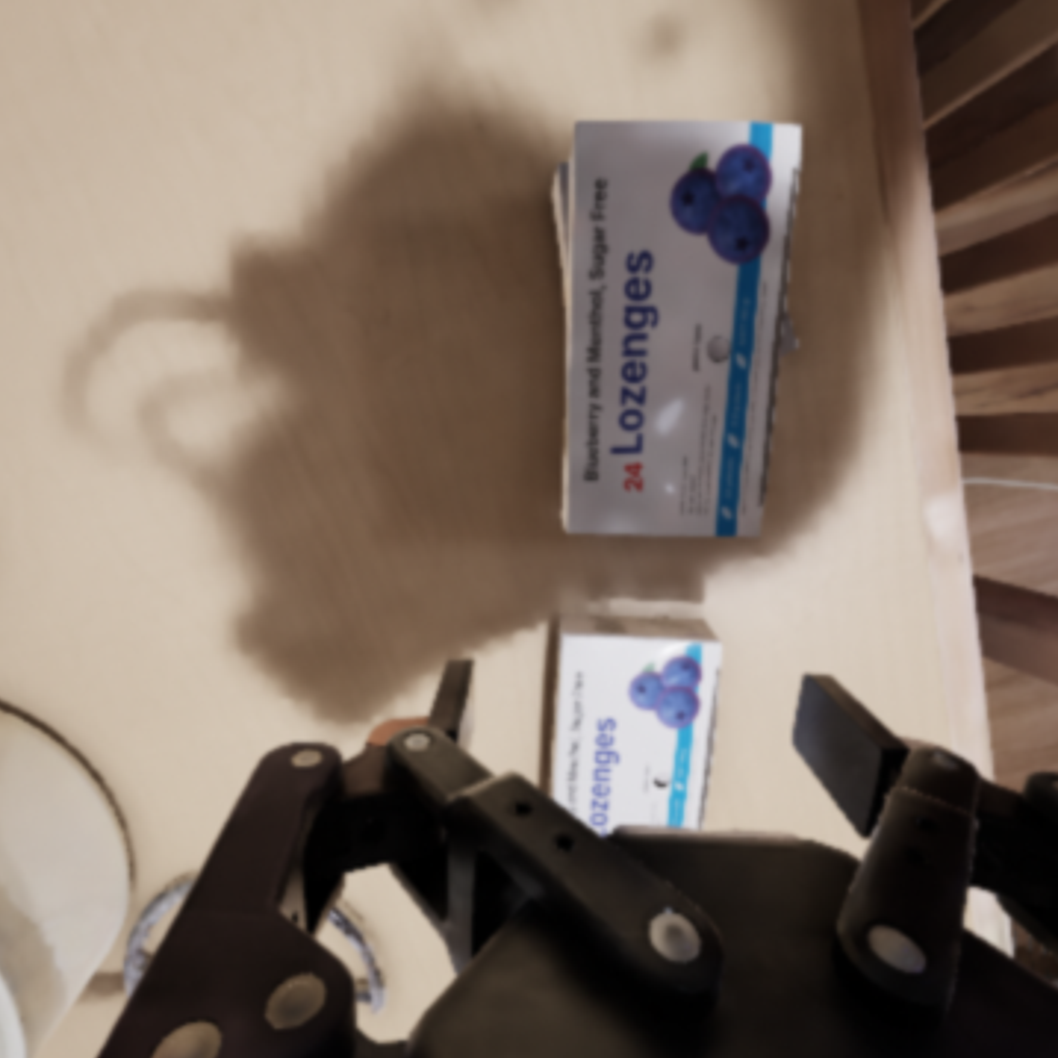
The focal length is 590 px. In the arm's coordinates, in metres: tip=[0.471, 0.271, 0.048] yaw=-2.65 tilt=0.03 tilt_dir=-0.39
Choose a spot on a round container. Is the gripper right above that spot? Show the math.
Round container: at (42, 897)
Going straight down, the gripper lands at: (598, 583)
Error right in the picture ~ -0.221 m
Error up in the picture ~ -0.127 m
Picture right, in the arm's axes = (cos(yaw), sin(yaw)) = (cos(-2.65), sin(-2.65)) = (-0.882, -0.472)
Picture up, in the arm's axes = (-sin(yaw), cos(yaw)) = (0.472, -0.882)
Move = error right * picture right + error up * picture up = -0.221 * (-0.882, -0.472) + (-0.127) * (0.472, -0.882) = (0.135, 0.216) m
Goal = tip + move = (0.471, 0.271) + (0.135, 0.216) = (0.606, 0.487) m
Distance to move = sqrt(0.135**2 + 0.216**2) = 0.255 m
Lined up (within 0.02 m)? 0.255 >= 0.02, so no
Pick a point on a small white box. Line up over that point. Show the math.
Small white box: at (676, 417)
Going straight down, the gripper lands at: (598, 583)
Error right in the picture ~ 0.014 m
Error up in the picture ~ 0.073 m
Picture right, in the arm's axes = (cos(yaw), sin(yaw)) = (cos(-2.65), sin(-2.65)) = (-0.882, -0.472)
Picture up, in the arm's axes = (-sin(yaw), cos(yaw)) = (0.472, -0.882)
Move = error right * picture right + error up * picture up = 0.014 * (-0.882, -0.472) + 0.073 * (0.472, -0.882) = (0.022, -0.071) m
Goal = tip + move = (0.471, 0.271) + (0.022, -0.071) = (0.493, 0.200) m
Distance to move = sqrt(0.022**2 + (-0.071)**2) = 0.074 m
Lined up to begin with (within 0.02 m)? 0.074 >= 0.02, so no
